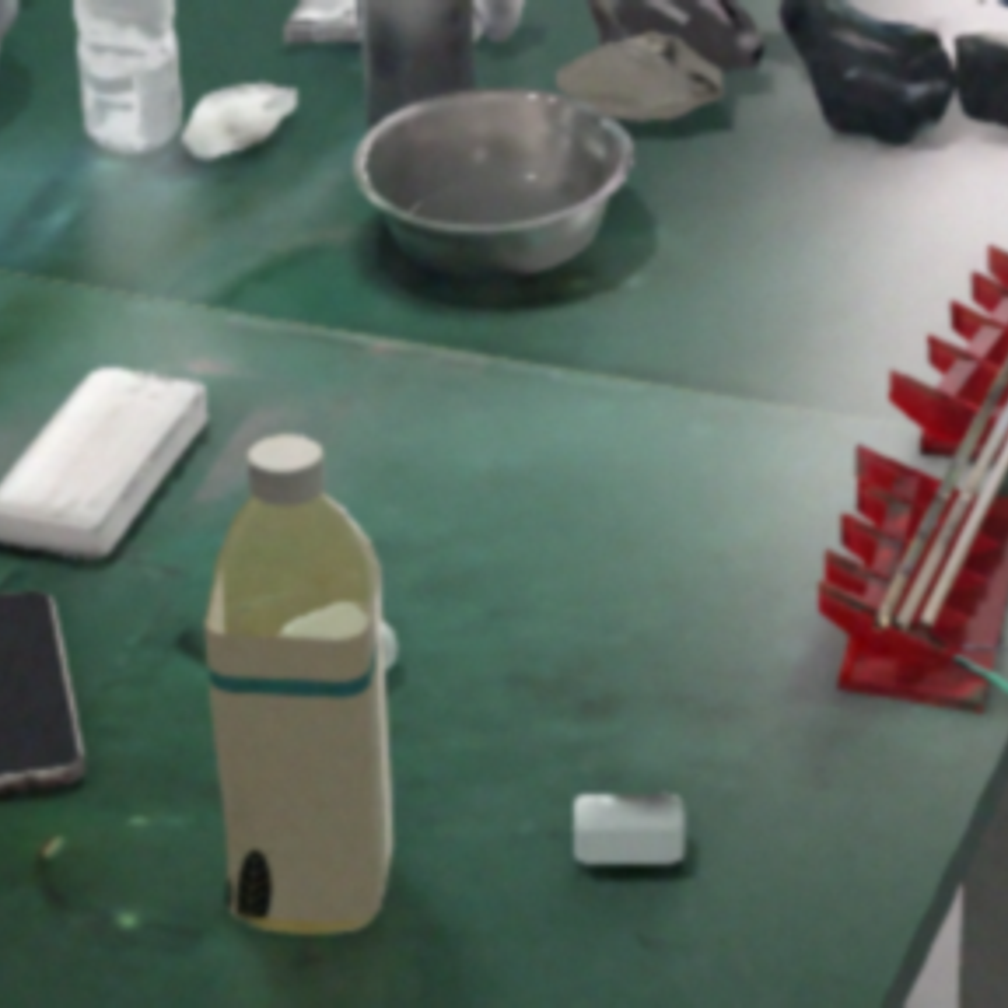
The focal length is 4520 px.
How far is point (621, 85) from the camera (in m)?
2.642
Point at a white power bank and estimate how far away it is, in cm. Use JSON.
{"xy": [113, 449], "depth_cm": 232.5}
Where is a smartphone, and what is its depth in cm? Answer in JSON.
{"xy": [22, 715], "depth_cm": 214.6}
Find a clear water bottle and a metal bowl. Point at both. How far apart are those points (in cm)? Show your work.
Clear water bottle: at (120, 75), depth ≈ 261.0 cm
Metal bowl: at (502, 169), depth ≈ 260.8 cm
Difference in the image plane ≈ 22.7 cm
Depth difference = 261.0 - 260.8 = 0.2 cm
Total distance = √(difference in the image plane² + depth difference²) = √(22.7² + 0.2²) = 22.7 cm
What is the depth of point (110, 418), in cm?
235.2
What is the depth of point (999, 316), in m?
2.410
